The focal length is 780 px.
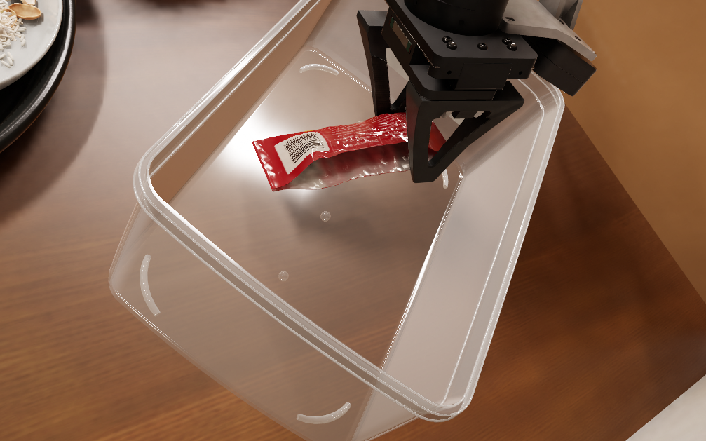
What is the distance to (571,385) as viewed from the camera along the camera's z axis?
552 millimetres

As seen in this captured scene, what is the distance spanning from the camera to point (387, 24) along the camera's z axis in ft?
1.471

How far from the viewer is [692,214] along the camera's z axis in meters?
0.696

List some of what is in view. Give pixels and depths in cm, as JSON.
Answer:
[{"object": "nutshell", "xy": [22, 10], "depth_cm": 46.2}]

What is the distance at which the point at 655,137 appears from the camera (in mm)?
706

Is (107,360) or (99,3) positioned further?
(99,3)

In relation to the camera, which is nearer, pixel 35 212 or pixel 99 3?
pixel 35 212

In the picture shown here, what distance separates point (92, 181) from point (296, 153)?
11.9 cm

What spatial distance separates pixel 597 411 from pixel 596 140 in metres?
0.296

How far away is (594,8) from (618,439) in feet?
1.297

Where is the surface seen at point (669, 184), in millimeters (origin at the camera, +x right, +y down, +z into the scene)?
(287, -33, 705)

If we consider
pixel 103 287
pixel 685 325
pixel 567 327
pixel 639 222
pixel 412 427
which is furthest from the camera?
pixel 639 222

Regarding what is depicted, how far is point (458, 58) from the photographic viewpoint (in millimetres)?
400

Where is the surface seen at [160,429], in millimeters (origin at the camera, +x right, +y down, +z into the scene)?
(-94, 102, 381)

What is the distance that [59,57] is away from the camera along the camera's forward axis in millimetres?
438

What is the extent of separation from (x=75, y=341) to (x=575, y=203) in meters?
0.451

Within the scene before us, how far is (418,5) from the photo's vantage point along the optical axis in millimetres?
421

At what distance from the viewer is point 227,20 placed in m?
0.569
